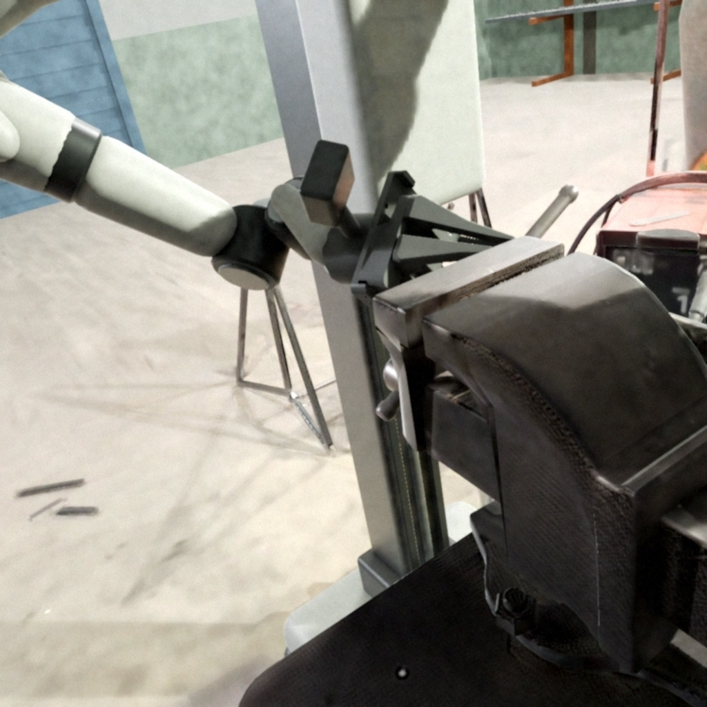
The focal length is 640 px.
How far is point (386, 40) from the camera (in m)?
0.602
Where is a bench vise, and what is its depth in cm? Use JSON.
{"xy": [612, 458], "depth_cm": 25.9}
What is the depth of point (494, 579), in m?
0.343
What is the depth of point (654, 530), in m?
0.253
